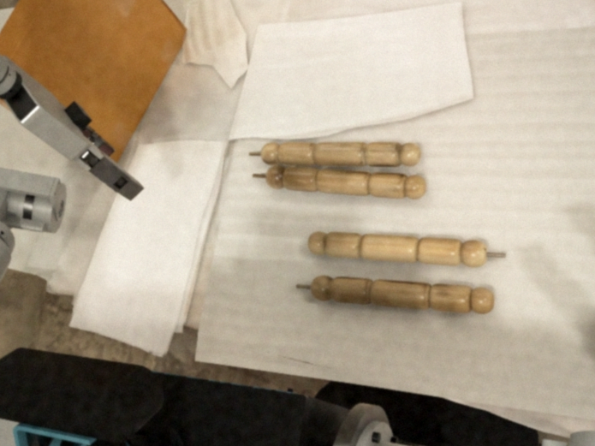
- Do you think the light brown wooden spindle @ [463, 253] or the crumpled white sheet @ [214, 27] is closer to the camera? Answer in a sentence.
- That would be the light brown wooden spindle.
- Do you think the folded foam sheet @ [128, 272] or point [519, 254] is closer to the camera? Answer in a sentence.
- That would be point [519, 254].
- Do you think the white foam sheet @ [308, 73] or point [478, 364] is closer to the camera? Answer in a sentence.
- That would be point [478, 364].
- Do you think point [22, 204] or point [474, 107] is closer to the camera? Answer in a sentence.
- That would be point [22, 204].
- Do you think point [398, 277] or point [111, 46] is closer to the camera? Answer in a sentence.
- That would be point [398, 277].
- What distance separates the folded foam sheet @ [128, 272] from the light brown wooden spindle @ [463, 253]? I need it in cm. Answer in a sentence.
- I get 70 centimeters.
